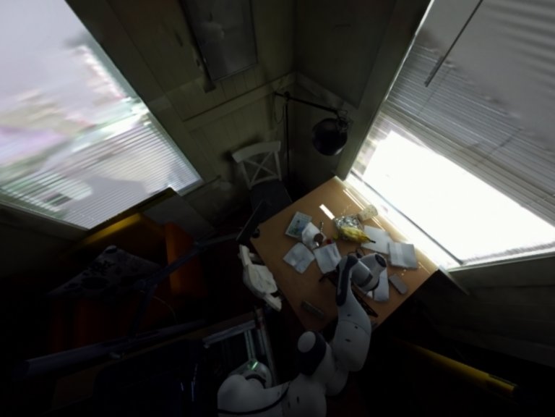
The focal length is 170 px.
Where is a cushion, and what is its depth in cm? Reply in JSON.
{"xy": [89, 284], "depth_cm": 119.9}
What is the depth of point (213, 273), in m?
1.860
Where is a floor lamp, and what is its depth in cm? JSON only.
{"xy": [332, 134], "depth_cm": 86.1}
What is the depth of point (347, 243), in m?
1.169
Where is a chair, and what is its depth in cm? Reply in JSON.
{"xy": [269, 192], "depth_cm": 171.7}
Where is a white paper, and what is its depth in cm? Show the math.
Pixel: (296, 255)
Edge pixels: (290, 249), (309, 264)
Apparent span = sqrt((309 - 290)**2 + (264 - 249)**2) = 24 px
Physical span ~ 15.6 cm
Distance from the camera = focal length * physical span / apparent span = 170 * 15.6 / 24 = 110.5 cm
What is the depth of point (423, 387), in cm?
134.2
